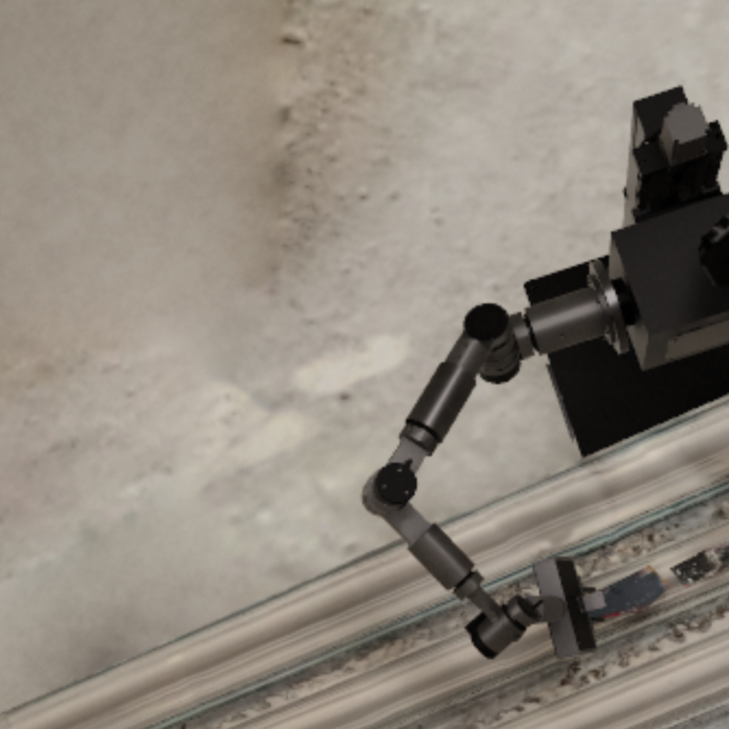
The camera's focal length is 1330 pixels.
**Question:** How far is point (129,712) to the dark blue-grey flat shard at (620,601)? Answer in a sentence.
**Answer:** It's about 0.91 meters.

**Question:** What distance separates the dark blue-grey flat shard at (620,601) from the camera? Tell me briefly.
**Answer:** 2.29 meters, roughly.

**Question:** Tell me the distance from the viewpoint to point (129,712). Tell me briefly.
**Answer:** Roughly 2.41 meters.

